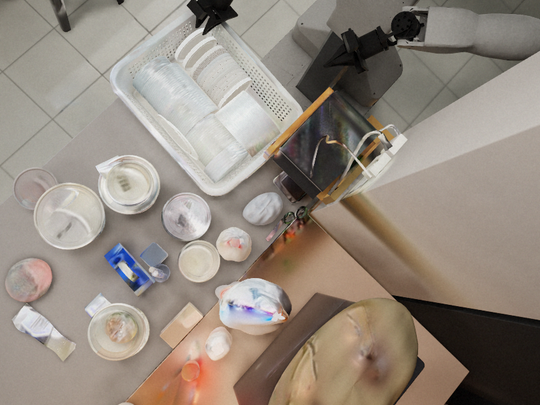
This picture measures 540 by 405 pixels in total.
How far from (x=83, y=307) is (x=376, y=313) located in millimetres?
778

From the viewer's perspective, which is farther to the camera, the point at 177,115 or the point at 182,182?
the point at 182,182

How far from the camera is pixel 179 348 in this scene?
4.123ft

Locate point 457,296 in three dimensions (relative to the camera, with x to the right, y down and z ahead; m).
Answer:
(0.397, 0.199, 0.987)

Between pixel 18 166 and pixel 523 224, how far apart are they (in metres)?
2.05

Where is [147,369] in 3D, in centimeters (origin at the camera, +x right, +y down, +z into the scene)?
(-33.2, 45.5, 125.7)

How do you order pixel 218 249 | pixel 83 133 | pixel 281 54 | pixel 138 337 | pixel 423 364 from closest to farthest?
pixel 423 364 < pixel 138 337 < pixel 218 249 < pixel 83 133 < pixel 281 54

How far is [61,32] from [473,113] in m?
2.04

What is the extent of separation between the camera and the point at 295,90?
206.4 centimetres

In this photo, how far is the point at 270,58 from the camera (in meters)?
2.06

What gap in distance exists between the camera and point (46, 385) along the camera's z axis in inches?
47.67

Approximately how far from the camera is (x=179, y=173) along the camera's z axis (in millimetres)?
1336

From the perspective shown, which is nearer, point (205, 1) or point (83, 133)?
point (205, 1)

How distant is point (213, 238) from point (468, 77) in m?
1.84

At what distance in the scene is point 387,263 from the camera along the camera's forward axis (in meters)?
1.17

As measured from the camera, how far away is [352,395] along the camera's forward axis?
0.91 meters

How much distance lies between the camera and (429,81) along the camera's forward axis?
8.023 ft
